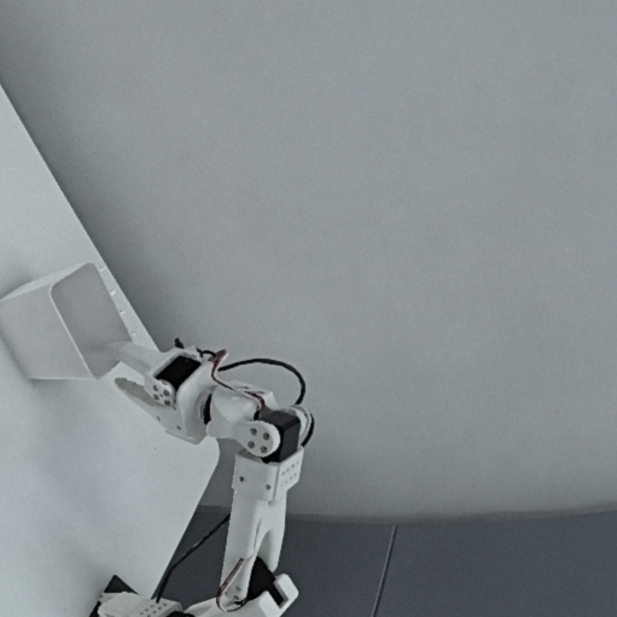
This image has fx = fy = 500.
### Taking the spot at pixel (234, 285) as the closer one, how much farther is the spot at pixel (376, 575)?
5.6 inches.

### What's the distance from my viewpoint to the white container at (69, 344)?
14.7 inches.

### Which is closest to the camera between the spot at pixel (446, 384) and the spot at pixel (283, 592)?
The spot at pixel (283, 592).

### For my depth test, please say which of the spot at pixel (364, 599) and the spot at pixel (558, 54) is the farther object.
The spot at pixel (364, 599).

### Tell me the distance from the camera to the spot at pixel (242, 535).
13.6 inches.

### How far do you reckon the spot at pixel (283, 592) is from the white container at (69, 344)?
10.7 inches.

